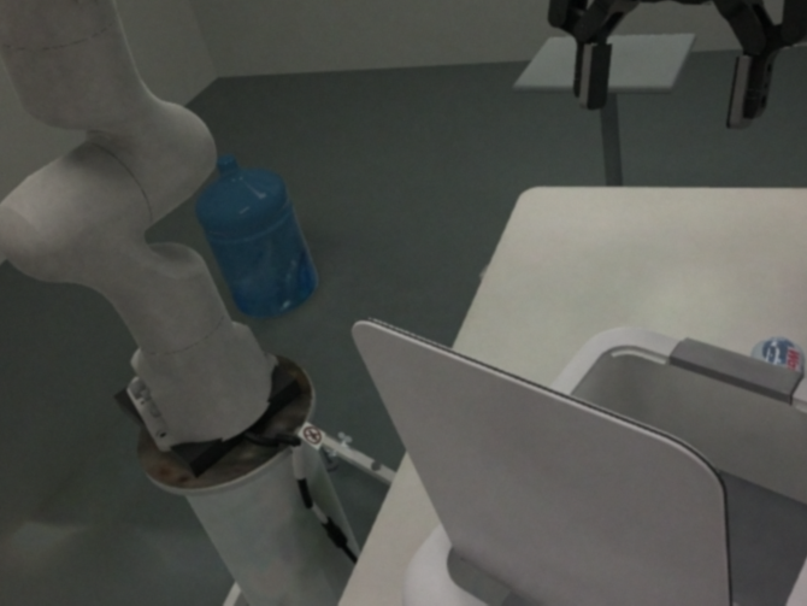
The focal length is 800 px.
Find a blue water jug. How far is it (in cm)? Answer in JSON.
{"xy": [278, 265], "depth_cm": 236.2}
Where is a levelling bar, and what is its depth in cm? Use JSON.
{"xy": [347, 454], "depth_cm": 180.3}
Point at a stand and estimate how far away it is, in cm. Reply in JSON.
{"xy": [655, 62], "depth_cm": 169.0}
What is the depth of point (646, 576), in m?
0.304
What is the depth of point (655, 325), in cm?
101.3
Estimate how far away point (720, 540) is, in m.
0.252
